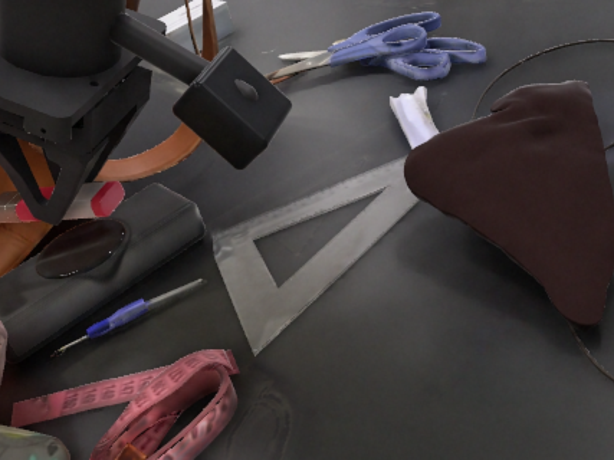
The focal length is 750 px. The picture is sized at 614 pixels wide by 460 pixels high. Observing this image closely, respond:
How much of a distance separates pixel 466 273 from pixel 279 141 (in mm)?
223

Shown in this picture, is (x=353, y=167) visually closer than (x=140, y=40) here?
No

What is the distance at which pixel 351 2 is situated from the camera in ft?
2.572

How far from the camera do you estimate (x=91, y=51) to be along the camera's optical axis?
32.2 centimetres

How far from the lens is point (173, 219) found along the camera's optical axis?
0.461m

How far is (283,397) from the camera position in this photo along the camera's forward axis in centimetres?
35.3

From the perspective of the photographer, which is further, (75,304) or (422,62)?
(422,62)

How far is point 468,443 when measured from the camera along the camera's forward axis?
307mm

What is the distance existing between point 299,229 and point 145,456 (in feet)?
0.586

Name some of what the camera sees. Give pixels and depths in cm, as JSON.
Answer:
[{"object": "black rectangular box", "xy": [118, 240], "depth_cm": 44.8}, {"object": "red white lighter", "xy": [105, 194], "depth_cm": 38.8}, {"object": "pink measuring tape", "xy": [166, 393], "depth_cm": 34.9}, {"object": "translucent grey set square", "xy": [262, 292], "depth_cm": 41.8}, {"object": "periwinkle blue handled scissors", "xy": [397, 28], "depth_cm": 62.4}]

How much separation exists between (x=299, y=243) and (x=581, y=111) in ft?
0.582

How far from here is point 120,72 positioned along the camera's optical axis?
0.339 meters

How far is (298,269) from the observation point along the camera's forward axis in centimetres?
43.1

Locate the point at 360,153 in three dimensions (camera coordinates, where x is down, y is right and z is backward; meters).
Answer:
(-0.054, 0.037, -0.522)

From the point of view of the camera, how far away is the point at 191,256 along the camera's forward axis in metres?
0.470

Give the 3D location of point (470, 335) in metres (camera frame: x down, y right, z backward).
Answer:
(0.050, 0.078, -0.355)

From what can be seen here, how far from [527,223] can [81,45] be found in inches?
8.62

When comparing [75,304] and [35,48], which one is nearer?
[35,48]
